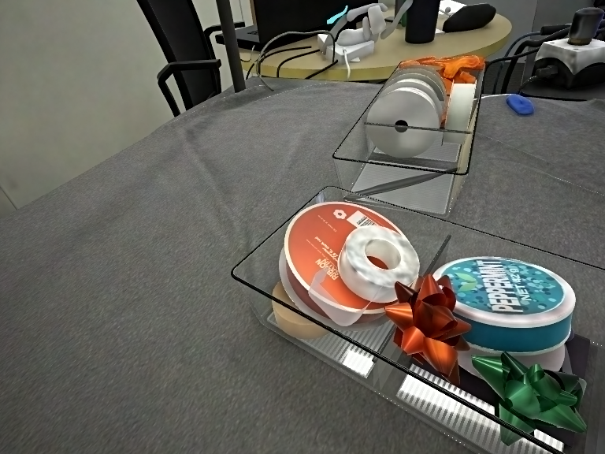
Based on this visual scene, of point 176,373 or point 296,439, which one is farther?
point 176,373

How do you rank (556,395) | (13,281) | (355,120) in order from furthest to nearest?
(355,120) > (13,281) > (556,395)

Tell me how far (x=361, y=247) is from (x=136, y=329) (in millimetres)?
189

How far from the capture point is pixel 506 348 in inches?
7.67

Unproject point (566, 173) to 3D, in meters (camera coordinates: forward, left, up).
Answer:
(0.398, -0.292, 0.059)

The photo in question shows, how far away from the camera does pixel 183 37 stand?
4.134ft

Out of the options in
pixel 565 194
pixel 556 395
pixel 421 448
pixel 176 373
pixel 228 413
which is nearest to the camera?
pixel 556 395

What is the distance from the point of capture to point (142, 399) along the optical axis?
0.789 feet

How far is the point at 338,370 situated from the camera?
24.5cm

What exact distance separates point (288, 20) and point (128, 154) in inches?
29.36

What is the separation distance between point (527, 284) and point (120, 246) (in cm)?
35.3

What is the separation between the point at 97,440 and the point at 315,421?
0.136 metres

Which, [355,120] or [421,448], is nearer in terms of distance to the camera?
[421,448]

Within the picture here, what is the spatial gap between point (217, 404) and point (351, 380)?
3.52 inches

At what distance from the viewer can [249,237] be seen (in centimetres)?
35.6

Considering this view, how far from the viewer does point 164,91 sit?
1029mm

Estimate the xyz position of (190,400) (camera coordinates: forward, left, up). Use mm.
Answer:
(236, 74, -114)

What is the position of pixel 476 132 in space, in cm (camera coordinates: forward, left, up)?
(49.1, -23.9, 12.9)

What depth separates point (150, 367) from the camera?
258mm

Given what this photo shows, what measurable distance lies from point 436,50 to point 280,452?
959 mm

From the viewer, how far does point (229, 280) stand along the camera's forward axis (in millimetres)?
316

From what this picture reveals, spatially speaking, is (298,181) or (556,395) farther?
(298,181)

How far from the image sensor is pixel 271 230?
1.198ft
